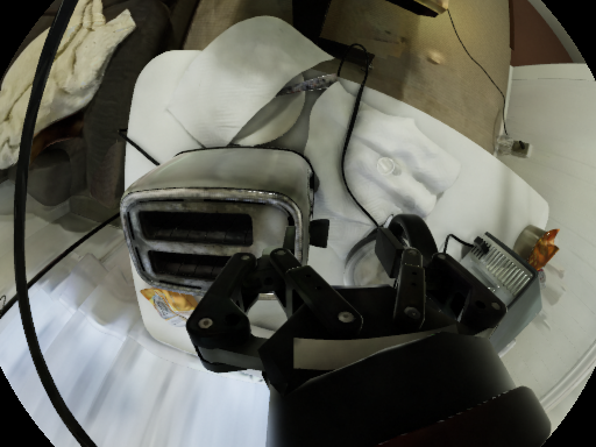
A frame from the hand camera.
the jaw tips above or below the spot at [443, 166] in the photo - below
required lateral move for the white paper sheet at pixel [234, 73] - left
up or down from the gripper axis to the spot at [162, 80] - up
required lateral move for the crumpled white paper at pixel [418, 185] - right
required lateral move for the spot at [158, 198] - left
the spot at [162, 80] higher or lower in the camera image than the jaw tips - higher
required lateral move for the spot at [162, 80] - left
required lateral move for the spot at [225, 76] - left
